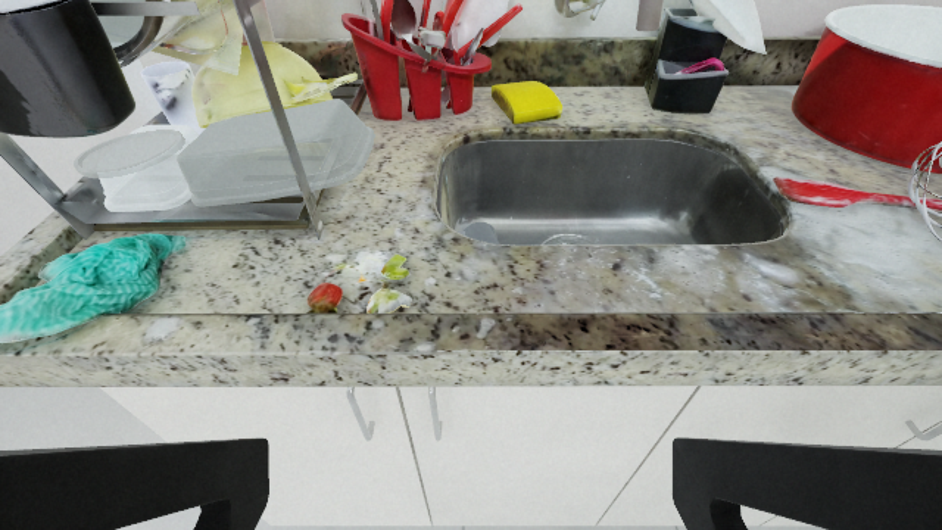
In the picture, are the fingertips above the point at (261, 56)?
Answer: no
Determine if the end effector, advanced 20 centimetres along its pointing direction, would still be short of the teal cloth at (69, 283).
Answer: yes
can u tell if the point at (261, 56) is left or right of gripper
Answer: left
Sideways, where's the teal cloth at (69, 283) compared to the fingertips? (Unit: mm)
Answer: left 345 millimetres
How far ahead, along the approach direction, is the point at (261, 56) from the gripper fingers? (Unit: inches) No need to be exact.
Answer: 10 inches
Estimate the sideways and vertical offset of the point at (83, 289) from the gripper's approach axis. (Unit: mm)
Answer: left 334 millimetres, up 22 millimetres
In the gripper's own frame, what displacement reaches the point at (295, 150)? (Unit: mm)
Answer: left 170 millimetres, up 152 millimetres, forward 311 millimetres
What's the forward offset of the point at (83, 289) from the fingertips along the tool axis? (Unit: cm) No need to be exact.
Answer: 27 centimetres
